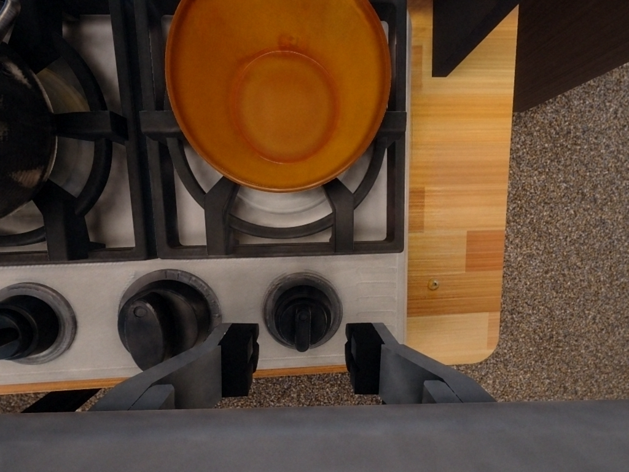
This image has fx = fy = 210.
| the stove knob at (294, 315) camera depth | 11.5 centimeters |
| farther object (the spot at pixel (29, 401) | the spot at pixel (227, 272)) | the spot at pixel (29, 401) |
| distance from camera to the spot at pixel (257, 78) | 9.7 centimeters |
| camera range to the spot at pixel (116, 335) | 12.6 centimeters |
